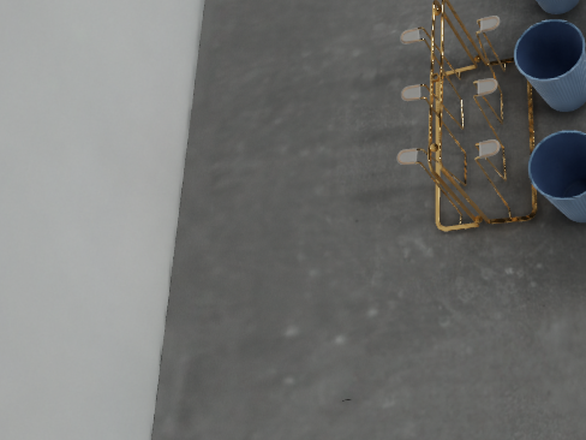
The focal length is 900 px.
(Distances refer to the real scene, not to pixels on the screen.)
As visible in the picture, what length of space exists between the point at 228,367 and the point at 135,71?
1.451 feet

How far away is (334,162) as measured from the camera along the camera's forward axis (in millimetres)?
1239

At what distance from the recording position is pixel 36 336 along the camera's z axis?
106.4cm

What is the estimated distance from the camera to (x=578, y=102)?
3.553ft

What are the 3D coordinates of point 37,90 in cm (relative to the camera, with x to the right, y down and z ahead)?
(-31.0, -15.9, 111.8)

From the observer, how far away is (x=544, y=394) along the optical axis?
998mm

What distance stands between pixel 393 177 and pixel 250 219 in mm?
215

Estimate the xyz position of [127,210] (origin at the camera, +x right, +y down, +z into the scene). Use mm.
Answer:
(-223, -14, 1249)

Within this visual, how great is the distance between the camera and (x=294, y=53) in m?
1.344

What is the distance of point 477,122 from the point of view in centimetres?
115.9

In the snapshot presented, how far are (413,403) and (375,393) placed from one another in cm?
5.1

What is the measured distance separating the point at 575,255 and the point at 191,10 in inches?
30.19

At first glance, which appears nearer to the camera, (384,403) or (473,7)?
(384,403)

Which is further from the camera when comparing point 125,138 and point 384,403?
point 125,138

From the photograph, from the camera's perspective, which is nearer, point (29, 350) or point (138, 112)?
point (29, 350)

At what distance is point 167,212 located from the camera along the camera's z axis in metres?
1.334

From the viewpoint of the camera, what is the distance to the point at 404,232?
115.1 centimetres
